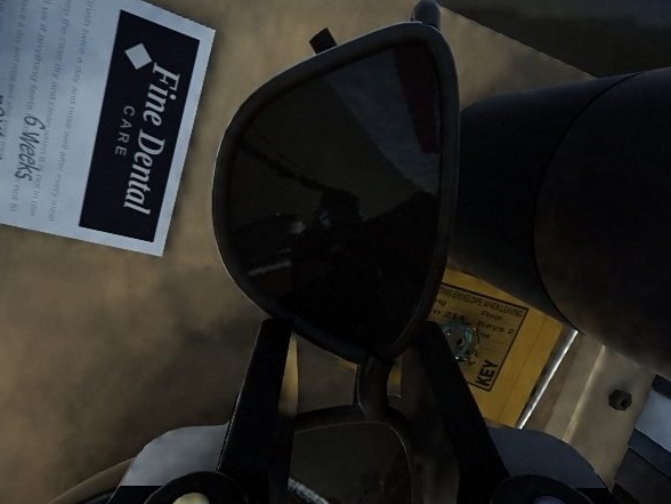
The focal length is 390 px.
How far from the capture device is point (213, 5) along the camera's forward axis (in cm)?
14.8

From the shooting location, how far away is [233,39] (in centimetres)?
15.3

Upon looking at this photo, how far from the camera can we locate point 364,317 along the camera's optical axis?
0.078m

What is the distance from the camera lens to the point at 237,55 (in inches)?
6.09

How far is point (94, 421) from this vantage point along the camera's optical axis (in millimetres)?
179

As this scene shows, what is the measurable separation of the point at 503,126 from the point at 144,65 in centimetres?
13.6

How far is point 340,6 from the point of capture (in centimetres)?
16.0

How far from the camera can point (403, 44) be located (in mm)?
68

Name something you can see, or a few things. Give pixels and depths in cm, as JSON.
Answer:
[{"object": "keys", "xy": [461, 330], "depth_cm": 21.6}, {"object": "sunglasses", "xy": [356, 137], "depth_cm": 7.0}, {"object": "white charging cable", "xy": [555, 364], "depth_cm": 24.8}]

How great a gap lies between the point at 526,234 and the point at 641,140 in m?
0.039

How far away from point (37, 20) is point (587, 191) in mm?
184

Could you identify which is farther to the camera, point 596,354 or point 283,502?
point 596,354

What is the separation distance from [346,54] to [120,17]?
118mm

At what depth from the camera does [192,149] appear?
0.160m

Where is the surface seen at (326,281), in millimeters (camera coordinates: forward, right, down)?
(77, -2, 6)

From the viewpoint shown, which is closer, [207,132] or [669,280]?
[669,280]

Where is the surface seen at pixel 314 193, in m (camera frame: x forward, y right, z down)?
(0.073, -0.004, -0.011)
